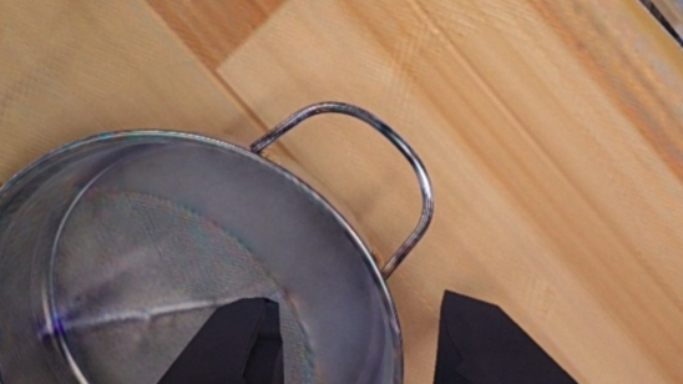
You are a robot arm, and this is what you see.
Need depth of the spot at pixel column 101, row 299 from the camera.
0.199 m
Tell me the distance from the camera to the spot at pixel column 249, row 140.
0.184 m
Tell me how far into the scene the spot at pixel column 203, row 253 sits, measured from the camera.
0.191 m
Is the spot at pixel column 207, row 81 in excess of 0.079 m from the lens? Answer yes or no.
Yes
